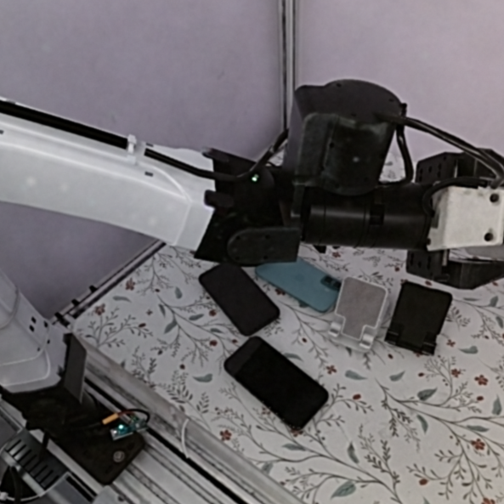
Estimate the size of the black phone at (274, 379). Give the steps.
Physical size ~ 14.8 cm
Opposite edges: (238, 348), (315, 415)
Size in pixels = sqrt((315 - 238)**2 + (415 - 348)**2) = 102 px
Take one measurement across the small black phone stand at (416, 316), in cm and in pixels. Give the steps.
Physical size ~ 6.9 cm
Opposite edges: (394, 310), (442, 325)
Size in pixels = sqrt((442 - 394)**2 + (325 - 310)**2) = 50 px
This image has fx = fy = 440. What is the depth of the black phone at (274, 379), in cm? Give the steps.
Depth = focal length * physical size / size in pixels = 440 * 14.8 / 102 = 63.8 cm
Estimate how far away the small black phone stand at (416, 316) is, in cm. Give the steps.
Depth = focal length * physical size / size in pixels = 440 * 6.9 / 50 = 60.7 cm
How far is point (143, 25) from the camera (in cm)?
65.3
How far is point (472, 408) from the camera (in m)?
0.60
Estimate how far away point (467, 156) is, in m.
0.36
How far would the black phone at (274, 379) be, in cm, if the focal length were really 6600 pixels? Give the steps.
Depth = focal length * physical size / size in pixels = 6600 * 14.8 / 102 = 957.6 cm
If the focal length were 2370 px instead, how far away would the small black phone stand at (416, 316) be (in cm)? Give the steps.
Depth = focal length * physical size / size in pixels = 2370 * 6.9 / 50 = 327.1 cm
